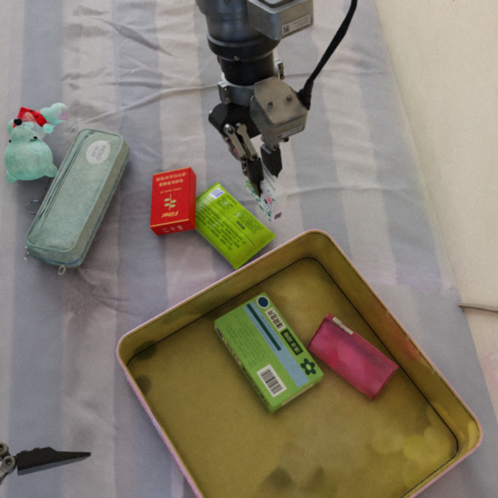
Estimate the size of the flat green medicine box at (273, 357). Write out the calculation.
Real span ≈ 12.1 cm
Edges: (239, 306), (298, 395)
Apparent span = sqrt((298 - 239)^2 + (395 - 306)^2) = 107 px
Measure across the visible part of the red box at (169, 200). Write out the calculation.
Real span ≈ 5.5 cm
Edges: (151, 200), (195, 201)
Apparent span = sqrt((195 - 151)^2 + (201 - 200)^2) = 44 px
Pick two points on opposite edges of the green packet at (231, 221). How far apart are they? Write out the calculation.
Real span ≈ 6.3 cm
Edges: (210, 243), (245, 208)
Apparent span = sqrt((245 - 210)^2 + (243 - 208)^2) = 49 px
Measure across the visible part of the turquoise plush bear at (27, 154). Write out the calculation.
Real span ≈ 5.7 cm
Edges: (5, 150), (52, 159)
Apparent span = sqrt((52 - 5)^2 + (159 - 150)^2) = 48 px
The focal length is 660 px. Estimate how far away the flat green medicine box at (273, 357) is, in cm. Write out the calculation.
Distance = focal length * real span / apparent span = 660 * 12.1 / 107 = 74.6 cm
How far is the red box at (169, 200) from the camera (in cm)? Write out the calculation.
Distance = focal length * real span / apparent span = 660 * 5.5 / 44 = 82.5 cm
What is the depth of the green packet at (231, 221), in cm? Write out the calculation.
Distance = focal length * real span / apparent span = 660 * 6.3 / 49 = 84.9 cm
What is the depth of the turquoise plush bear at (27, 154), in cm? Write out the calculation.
Distance = focal length * real span / apparent span = 660 * 5.7 / 48 = 78.4 cm
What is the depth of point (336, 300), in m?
0.802
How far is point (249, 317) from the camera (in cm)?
75.9
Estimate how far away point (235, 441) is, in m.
0.717
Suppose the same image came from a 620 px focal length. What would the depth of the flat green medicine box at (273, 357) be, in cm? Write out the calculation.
Distance = focal length * real span / apparent span = 620 * 12.1 / 107 = 70.1 cm
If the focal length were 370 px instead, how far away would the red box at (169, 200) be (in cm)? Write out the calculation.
Distance = focal length * real span / apparent span = 370 * 5.5 / 44 = 46.2 cm
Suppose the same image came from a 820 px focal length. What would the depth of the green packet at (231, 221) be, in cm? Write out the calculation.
Distance = focal length * real span / apparent span = 820 * 6.3 / 49 = 105.4 cm
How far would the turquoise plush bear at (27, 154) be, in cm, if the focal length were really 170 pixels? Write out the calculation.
Distance = focal length * real span / apparent span = 170 * 5.7 / 48 = 20.2 cm
